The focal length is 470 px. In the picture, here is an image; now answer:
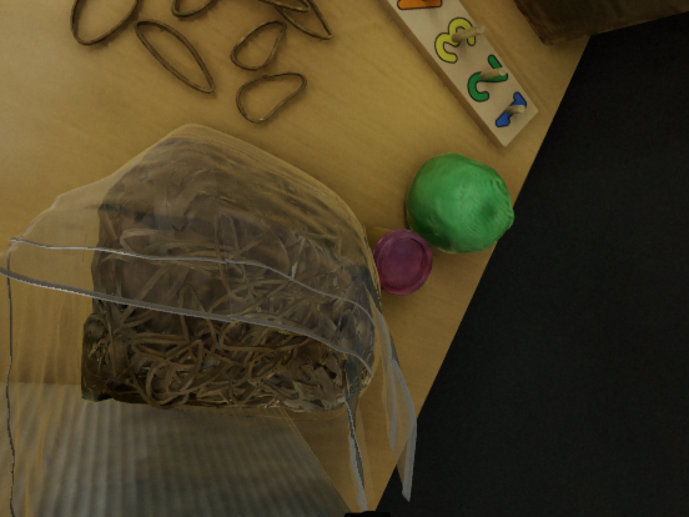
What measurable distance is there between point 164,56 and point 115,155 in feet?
0.237

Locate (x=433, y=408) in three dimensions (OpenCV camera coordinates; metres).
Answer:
(0.093, 0.148, 0.492)

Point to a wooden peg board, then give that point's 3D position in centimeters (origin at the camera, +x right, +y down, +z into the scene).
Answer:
(473,84), at (11.0, -14.8, 37.8)

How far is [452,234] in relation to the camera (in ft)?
1.139

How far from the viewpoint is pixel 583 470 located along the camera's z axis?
1.136 ft

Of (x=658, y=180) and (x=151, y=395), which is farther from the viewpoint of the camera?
(x=658, y=180)

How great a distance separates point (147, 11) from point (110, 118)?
73mm

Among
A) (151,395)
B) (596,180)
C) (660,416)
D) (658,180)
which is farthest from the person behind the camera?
(596,180)

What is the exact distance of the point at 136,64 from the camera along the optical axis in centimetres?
29.7

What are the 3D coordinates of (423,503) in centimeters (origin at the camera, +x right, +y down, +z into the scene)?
(7.6, 22.3, 46.1)

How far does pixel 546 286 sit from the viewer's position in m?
0.425

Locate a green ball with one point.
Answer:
[477,206]

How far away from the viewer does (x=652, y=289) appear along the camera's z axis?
34.4 centimetres

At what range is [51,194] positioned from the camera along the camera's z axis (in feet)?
0.980

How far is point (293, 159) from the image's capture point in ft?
1.151

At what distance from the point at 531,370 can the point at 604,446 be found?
8.2 centimetres

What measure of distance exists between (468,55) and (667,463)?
12.55 inches

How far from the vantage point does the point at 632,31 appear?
0.438 meters

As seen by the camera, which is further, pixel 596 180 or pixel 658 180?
pixel 596 180
